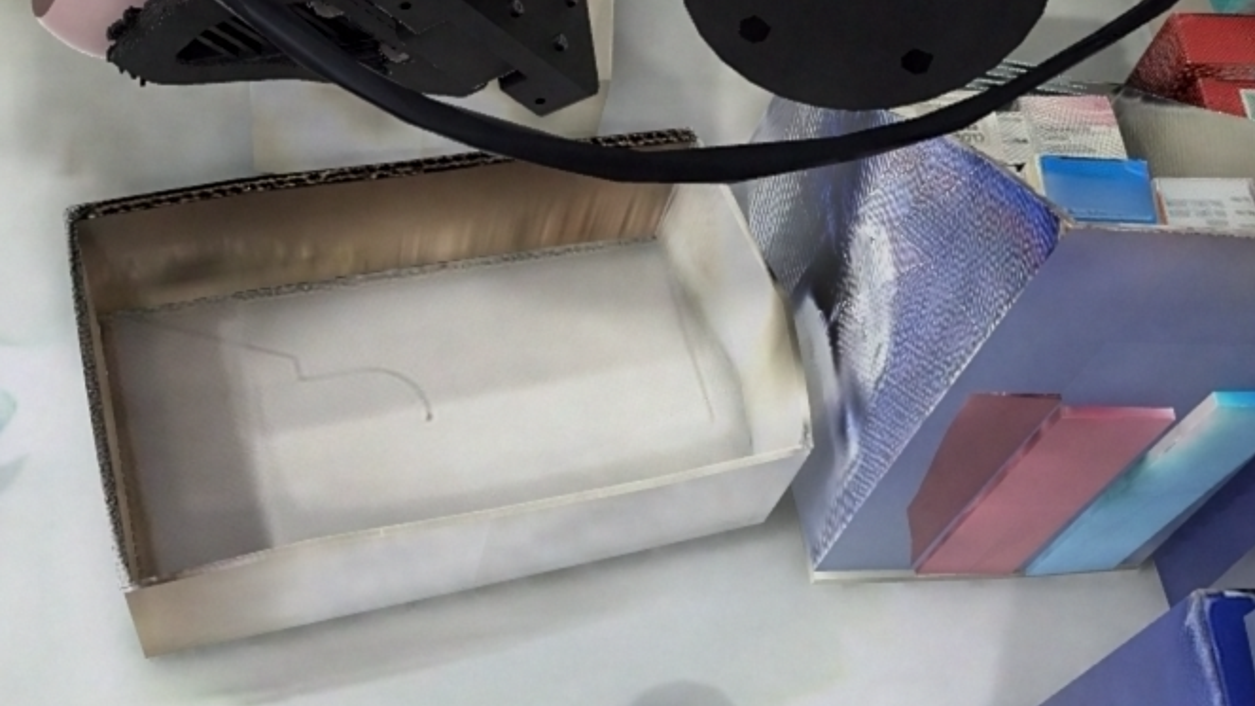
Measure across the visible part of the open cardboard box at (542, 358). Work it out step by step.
True size ≈ 20.6 cm
Edge pixels: (92, 434), (793, 317)
Apparent size = √((793 - 92)² + (434 - 317)²) = 711 px
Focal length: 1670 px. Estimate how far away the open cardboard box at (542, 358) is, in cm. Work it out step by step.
Distance from the camera = focal length × true size / apparent size = 1670 × 20.6 / 711 = 48.4 cm
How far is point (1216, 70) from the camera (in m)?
0.518
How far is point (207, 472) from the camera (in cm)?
48.7
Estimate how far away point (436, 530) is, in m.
0.440
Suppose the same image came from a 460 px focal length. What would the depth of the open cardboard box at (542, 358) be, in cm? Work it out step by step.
Distance from the camera = focal length × true size / apparent size = 460 × 20.6 / 711 = 13.3 cm
